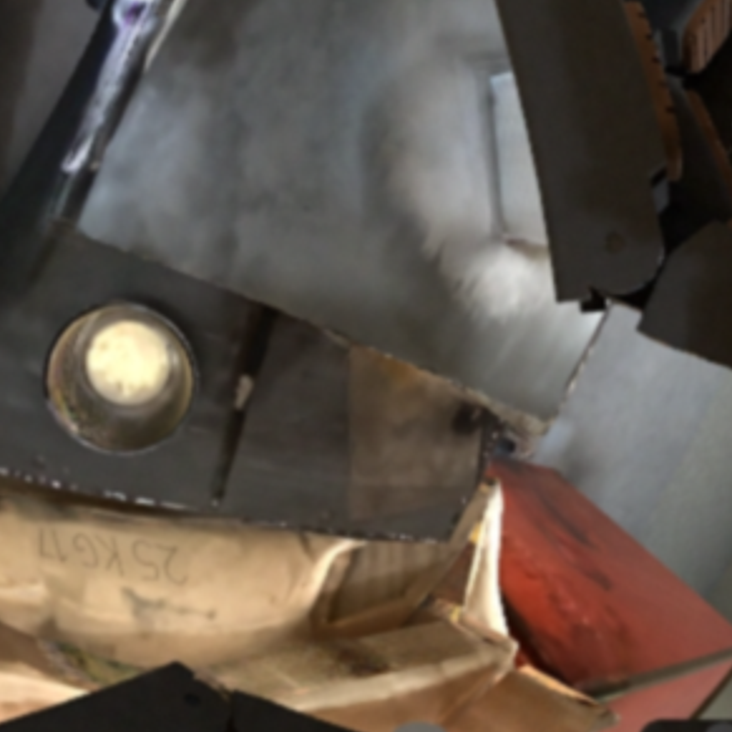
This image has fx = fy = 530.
| foreground pick, the grey steel plate seen at <242, 179> vs the small bowl seen at <134, 403> | grey steel plate |
| sensor-to-pixel <378, 484> distance (centimeters) | 44.3 |
| sensor-to-pixel <396, 282> distance (centimeters) | 28.4 |
| the small bowl seen at <134, 403> → the grey steel plate seen at <242, 179> length (centimeters) | 19.1 |
| pixel <433, 700> distance to camera (centimeters) | 40.7 |
| point-to-point distance pixel <295, 308>–pixel <378, 484> (centimeters) | 22.1 |
| greater camera distance (pixel <232, 207>, pixel <454, 350>) | pixel <454, 350> |
| shallower of pixel <295, 308> and pixel <486, 401> | pixel <295, 308> |
